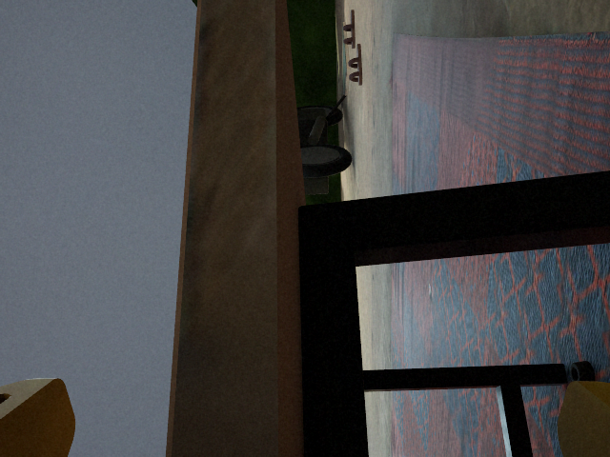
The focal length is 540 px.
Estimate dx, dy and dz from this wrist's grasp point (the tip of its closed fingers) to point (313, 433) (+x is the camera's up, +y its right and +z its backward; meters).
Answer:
(-0.037, 0.002, -0.081)

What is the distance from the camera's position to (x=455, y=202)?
0.662 feet

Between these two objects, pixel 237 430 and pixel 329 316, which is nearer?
pixel 237 430

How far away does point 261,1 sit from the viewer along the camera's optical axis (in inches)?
5.23

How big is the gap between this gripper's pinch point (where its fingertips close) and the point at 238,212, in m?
0.039

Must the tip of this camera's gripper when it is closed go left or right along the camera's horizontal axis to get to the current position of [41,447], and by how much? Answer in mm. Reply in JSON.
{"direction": "left", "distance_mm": 46}

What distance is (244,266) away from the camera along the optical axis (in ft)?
0.346

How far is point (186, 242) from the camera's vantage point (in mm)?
108

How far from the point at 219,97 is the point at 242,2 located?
29 mm

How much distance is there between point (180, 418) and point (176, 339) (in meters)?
0.014

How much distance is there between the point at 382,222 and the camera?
0.671 ft

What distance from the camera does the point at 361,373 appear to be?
185mm

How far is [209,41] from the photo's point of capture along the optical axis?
0.421 feet

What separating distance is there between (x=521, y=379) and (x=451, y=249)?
17.64 inches

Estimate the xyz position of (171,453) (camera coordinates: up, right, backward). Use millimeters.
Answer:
(-38, -23, -92)

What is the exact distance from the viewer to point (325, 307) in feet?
0.643

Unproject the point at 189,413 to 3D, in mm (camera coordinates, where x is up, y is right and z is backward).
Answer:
(-32, -20, -95)

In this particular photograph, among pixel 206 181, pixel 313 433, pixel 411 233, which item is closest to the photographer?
pixel 206 181

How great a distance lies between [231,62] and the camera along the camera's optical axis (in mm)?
126

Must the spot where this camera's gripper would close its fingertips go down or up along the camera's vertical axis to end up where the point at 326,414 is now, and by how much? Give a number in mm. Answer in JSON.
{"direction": "down", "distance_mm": 31}

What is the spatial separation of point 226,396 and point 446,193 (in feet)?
0.441

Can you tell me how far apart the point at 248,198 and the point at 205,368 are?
3.5cm

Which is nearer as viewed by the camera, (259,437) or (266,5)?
(259,437)

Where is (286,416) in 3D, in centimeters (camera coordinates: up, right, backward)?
(-3.9, -0.4, -11.3)

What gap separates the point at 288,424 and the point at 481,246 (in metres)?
0.117

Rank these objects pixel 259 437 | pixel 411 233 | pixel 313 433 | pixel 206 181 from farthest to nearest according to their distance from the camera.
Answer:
pixel 411 233 → pixel 313 433 → pixel 206 181 → pixel 259 437
